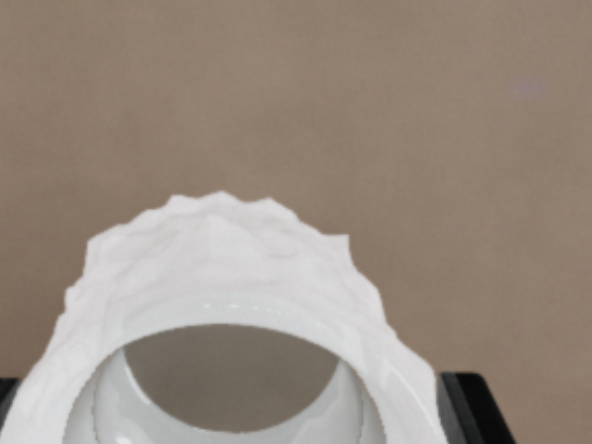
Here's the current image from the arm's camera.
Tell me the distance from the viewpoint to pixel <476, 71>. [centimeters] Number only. 25.6
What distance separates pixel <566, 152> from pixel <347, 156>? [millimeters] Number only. 49
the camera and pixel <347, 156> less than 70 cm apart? yes
